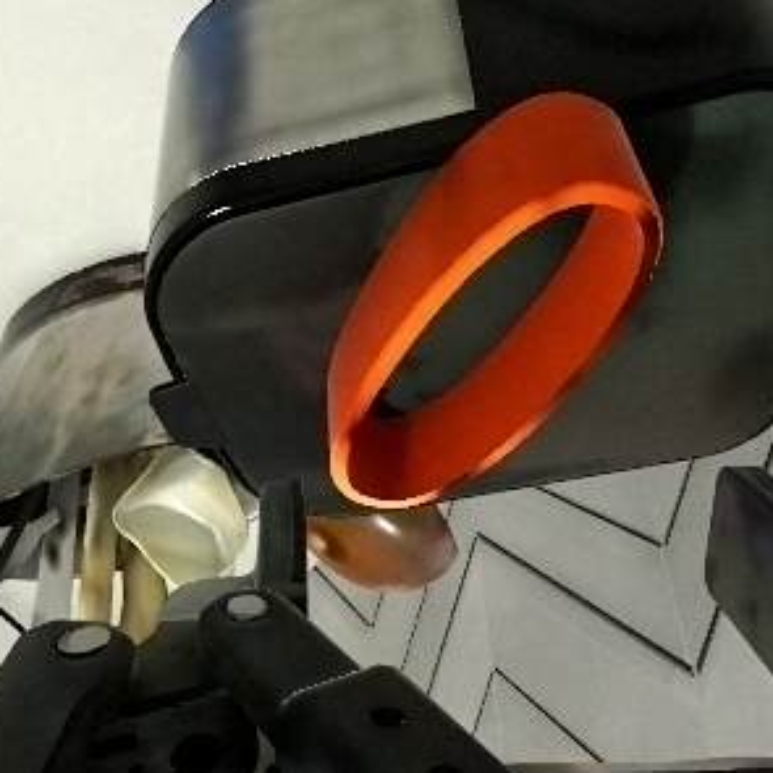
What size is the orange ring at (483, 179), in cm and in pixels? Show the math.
True size ~ 10.6 cm
Edges: (339, 489), (626, 131)
Size in the image = sqrt((626 - 339)**2 + (489 - 131)**2) = 459 px
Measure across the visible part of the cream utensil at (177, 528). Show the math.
True size ~ 5.8 cm
Edges: (147, 560), (230, 476)
Size in the image = sqrt((230 - 147)**2 + (560 - 476)**2) = 118 px
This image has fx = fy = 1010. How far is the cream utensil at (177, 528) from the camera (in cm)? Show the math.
Distance from the camera = focal length * true size / size in the image = 1010 * 5.8 / 118 = 49.6 cm
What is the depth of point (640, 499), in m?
0.491
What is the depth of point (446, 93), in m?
0.222
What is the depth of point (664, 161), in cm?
21.4
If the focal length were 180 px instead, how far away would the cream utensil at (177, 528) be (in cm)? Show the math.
Distance from the camera = focal length * true size / size in the image = 180 * 5.8 / 118 = 8.8 cm
